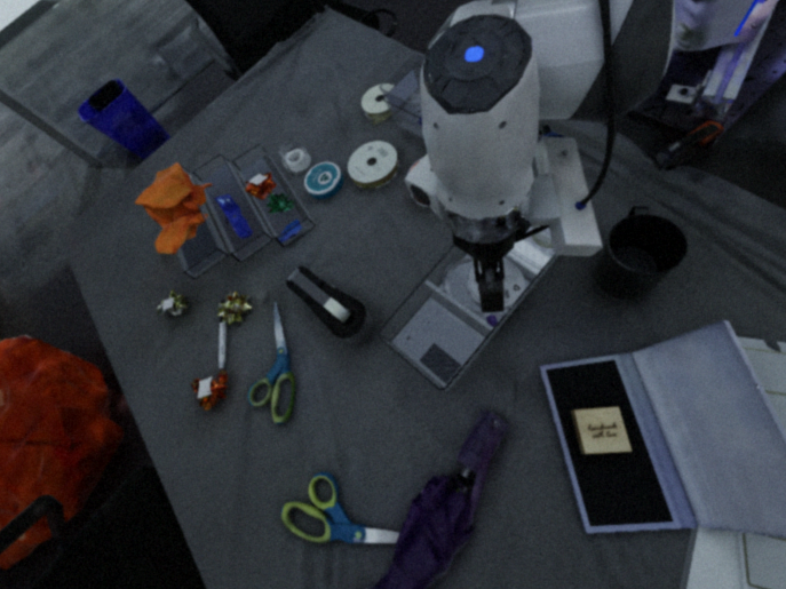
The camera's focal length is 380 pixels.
Q: Is the white ribbon spool at (380, 162)'s width under 50 mm?
(A) Yes (B) No
A: B
Q: What depth would a depth sensor at the camera report for the white ribbon spool at (380, 162)?
(A) 361 mm (B) 730 mm (C) 178 mm (D) 88 mm
A: B
